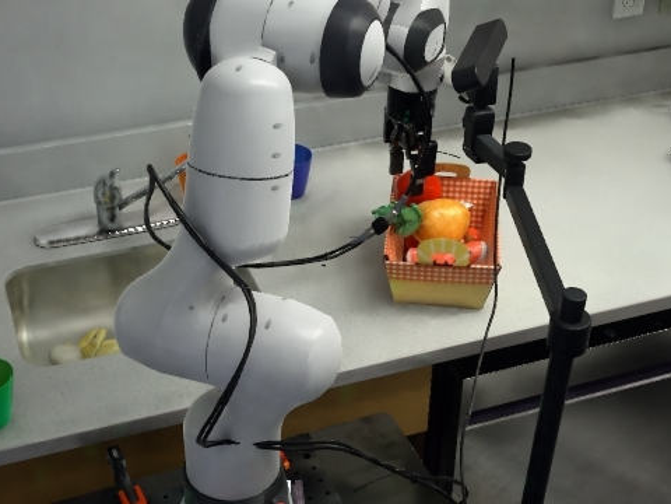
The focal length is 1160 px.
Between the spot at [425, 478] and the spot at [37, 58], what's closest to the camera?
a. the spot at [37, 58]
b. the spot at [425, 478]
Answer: b
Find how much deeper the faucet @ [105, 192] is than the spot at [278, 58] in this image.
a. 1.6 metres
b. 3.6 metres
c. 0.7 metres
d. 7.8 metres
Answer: c
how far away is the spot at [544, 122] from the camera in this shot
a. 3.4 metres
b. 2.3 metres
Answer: b
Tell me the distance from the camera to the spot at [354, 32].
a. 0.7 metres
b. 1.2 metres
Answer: b
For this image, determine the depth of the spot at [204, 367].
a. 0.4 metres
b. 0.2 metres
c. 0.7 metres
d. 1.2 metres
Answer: d
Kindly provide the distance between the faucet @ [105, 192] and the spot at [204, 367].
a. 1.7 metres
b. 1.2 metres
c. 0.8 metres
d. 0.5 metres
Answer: c
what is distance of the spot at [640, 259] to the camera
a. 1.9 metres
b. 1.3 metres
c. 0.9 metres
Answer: a
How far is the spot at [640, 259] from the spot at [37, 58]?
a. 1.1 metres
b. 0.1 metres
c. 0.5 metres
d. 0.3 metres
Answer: a
